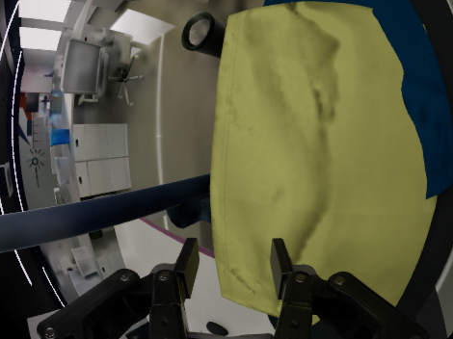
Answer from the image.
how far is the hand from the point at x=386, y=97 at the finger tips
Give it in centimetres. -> 16.3
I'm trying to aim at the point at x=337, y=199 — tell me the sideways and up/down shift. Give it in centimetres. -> right by 8.5, up by 2.2
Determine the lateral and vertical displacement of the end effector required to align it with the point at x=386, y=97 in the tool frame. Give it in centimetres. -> right by 12.2, up by 10.7
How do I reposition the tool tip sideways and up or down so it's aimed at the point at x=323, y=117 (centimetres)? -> right by 7.2, up by 8.9
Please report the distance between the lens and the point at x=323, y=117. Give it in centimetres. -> 14.9
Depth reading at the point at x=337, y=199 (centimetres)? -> 14.3
